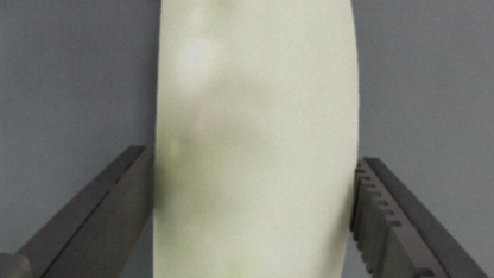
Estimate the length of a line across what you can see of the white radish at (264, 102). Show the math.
True size ≈ 3.9 cm
Edges: (156, 105), (358, 101)
Apparent size = sqrt((358 - 156)^2 + (105 - 101)^2) = 202 px
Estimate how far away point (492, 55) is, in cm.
16.9
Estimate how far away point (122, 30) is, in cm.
17.2
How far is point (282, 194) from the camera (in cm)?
7.6
